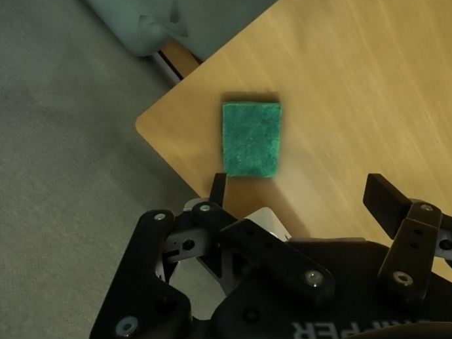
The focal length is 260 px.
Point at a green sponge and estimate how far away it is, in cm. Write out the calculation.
Pixel: (253, 122)
Endpoints: (250, 176), (252, 101)
Size in the image = √((252 − 250)² + (176 − 101)²) = 75 px
Physical size ≈ 8.3 cm
Distance = focal length × physical size / size in the image = 260 × 8.3 / 75 = 28.8 cm
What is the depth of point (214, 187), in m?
0.137
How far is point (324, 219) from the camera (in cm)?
33.8
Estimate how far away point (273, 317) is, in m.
0.069
